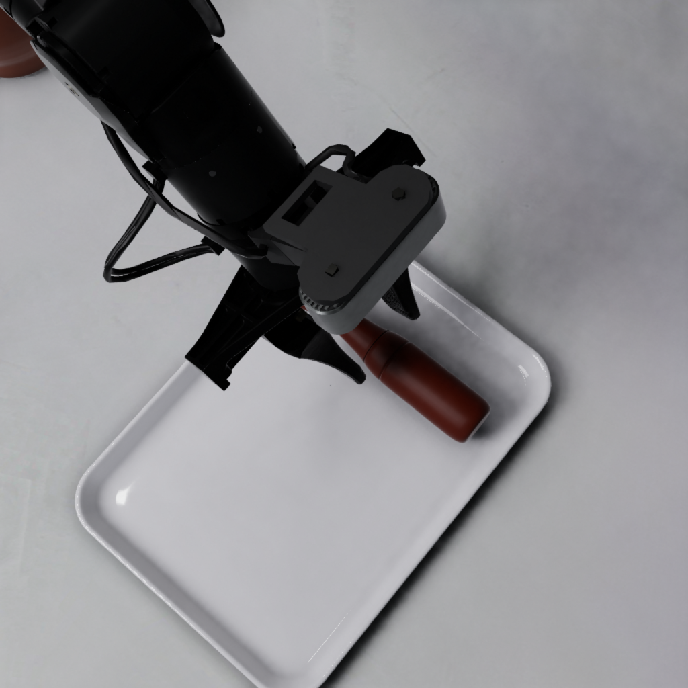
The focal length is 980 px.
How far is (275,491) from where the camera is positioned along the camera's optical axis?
596 mm

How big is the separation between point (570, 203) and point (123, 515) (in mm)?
353

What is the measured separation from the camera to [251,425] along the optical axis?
60.9 cm

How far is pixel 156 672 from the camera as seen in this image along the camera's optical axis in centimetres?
57.3

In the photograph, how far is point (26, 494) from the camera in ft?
1.99

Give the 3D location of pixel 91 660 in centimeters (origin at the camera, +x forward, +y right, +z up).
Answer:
(57.6, -14.9, -18.7)

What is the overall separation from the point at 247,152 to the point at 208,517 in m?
0.25

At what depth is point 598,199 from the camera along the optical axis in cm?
65.1

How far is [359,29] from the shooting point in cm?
69.8

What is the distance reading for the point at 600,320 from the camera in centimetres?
62.6

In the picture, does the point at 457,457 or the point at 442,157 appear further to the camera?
the point at 442,157

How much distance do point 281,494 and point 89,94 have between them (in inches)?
11.41

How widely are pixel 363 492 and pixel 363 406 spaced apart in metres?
0.05

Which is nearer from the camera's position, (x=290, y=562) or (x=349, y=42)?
(x=290, y=562)

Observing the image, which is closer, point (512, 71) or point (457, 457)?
point (457, 457)

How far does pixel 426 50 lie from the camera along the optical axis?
69.1cm

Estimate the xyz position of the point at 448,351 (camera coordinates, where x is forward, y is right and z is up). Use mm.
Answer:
(619, 66, -4)

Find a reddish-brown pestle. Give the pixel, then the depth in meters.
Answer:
(411,364), 0.584 meters
